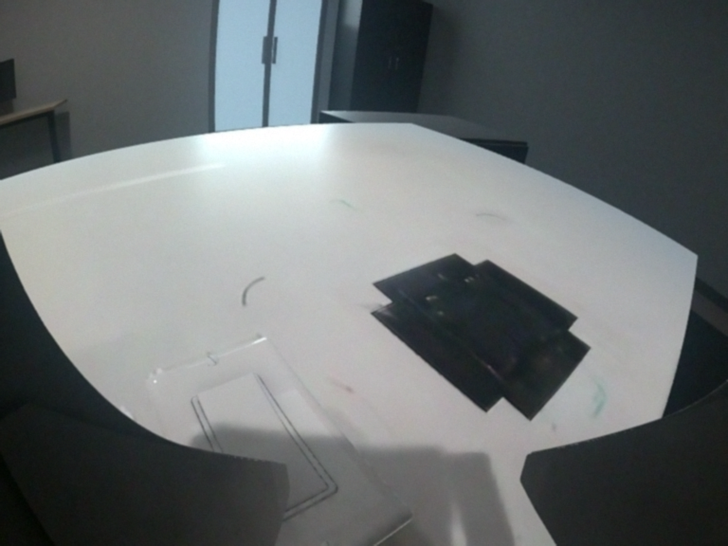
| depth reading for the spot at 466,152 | 28.7 inches |
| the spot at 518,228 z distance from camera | 15.8 inches |
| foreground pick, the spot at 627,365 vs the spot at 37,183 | The spot at 627,365 |
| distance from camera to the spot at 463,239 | 14.0 inches |
